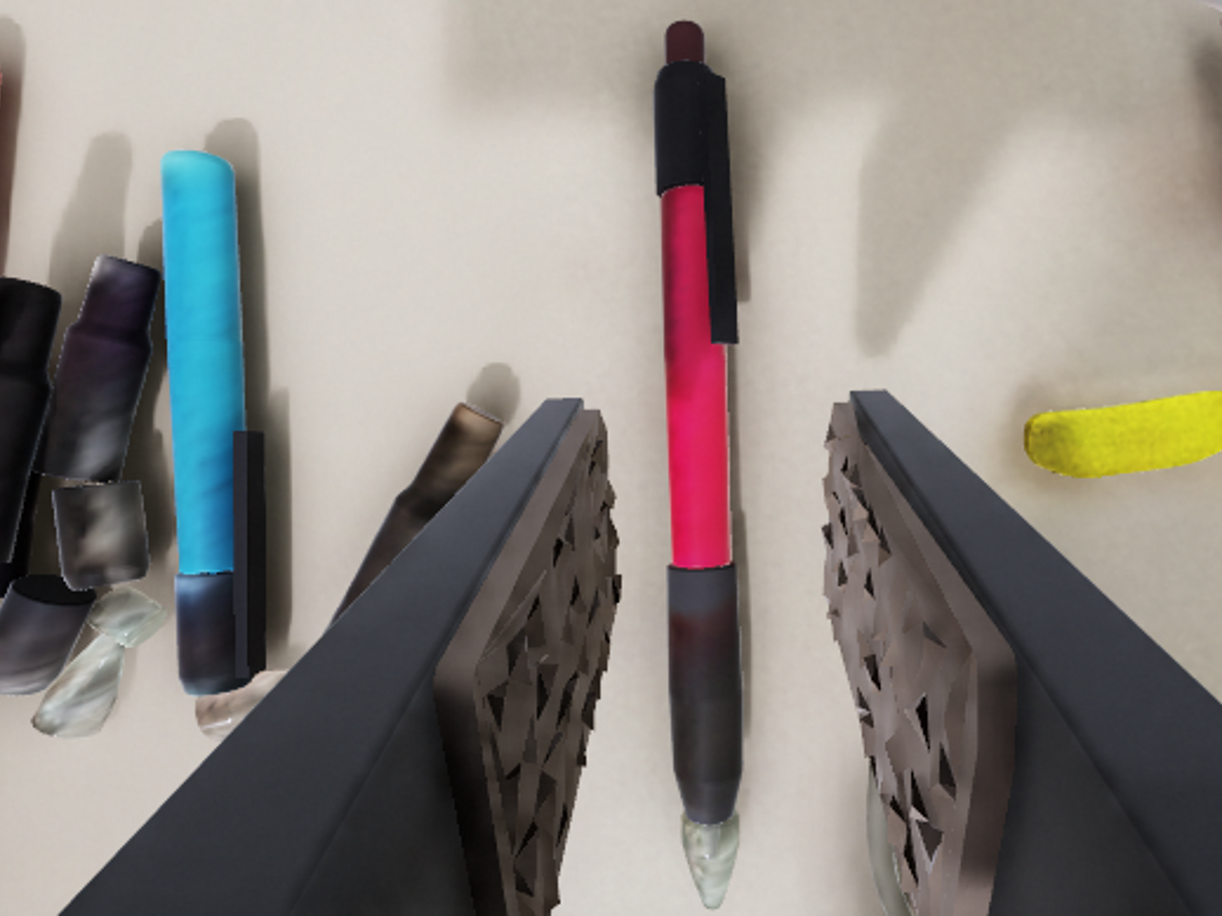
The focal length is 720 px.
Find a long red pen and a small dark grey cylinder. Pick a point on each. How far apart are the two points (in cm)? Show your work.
Long red pen: at (676, 114), depth ≈ 11.1 cm
Small dark grey cylinder: at (102, 516), depth ≈ 11.3 cm
Difference in the image plane ≈ 10.9 cm
Depth difference = 11.3 − 11.1 = 0.2 cm
Distance = √(difference in the image plane² + depth difference²) = √(10.9² + 0.2²) = 10.9 cm
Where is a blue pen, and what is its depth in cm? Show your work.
Location: (210, 589)
Edge pixels: (207, 153), (225, 692)
Apparent size = √((225 − 207)² + (692 − 153)²) = 539 px
Real size ≈ 8.5 cm
Distance from the camera = focal length × real size ÷ apparent size = 720 × 8.5 ÷ 539 = 11.4 cm
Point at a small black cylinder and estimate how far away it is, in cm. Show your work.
Location: (90, 387)
Edge pixels: (74, 479), (129, 261)
Apparent size = √((129 − 74)² + (479 − 261)²) = 225 px
Real size ≈ 3.5 cm
Distance from the camera = focal length × real size ÷ apparent size = 720 × 3.5 ÷ 225 = 11.2 cm
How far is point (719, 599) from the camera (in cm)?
11.1
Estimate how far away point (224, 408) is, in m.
0.114
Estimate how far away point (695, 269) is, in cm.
11.2
